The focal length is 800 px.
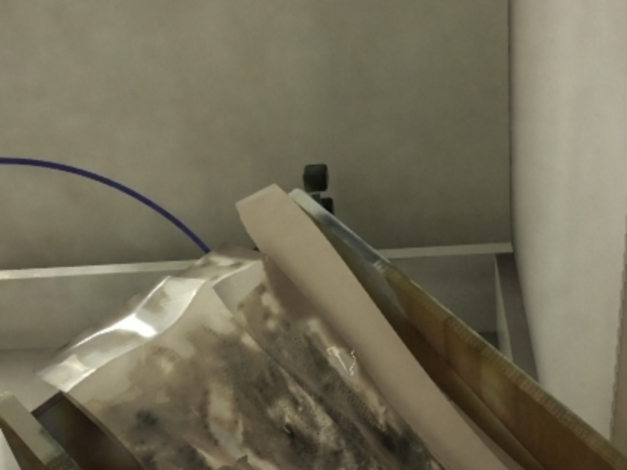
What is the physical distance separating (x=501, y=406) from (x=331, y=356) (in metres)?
0.079

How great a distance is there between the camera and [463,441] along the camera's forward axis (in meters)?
0.338

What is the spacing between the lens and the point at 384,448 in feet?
1.065

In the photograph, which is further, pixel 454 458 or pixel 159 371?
pixel 454 458

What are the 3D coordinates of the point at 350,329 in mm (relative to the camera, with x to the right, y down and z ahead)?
(16, 41, 345)

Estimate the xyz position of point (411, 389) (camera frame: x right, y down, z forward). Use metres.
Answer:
(0.041, 0.065, 0.341)

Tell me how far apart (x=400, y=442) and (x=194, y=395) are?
0.088 m

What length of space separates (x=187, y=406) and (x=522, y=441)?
14.9 cm

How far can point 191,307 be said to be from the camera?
1.033ft

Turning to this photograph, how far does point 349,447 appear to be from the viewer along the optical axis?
30.3cm

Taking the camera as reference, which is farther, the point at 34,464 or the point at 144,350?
the point at 144,350

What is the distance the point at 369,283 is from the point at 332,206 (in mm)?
471

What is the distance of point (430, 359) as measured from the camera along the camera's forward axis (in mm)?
366

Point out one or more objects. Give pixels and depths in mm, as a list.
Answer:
- plastic packet (282,338): 333 mm
- clear plastic packaging (156,361): 304 mm
- long beige strip (400,375): 342 mm

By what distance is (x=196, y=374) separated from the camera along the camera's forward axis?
0.309 metres

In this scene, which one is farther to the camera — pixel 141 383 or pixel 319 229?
pixel 319 229

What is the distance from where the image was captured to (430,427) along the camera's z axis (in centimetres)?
33.8

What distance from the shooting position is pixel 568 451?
1.104 ft
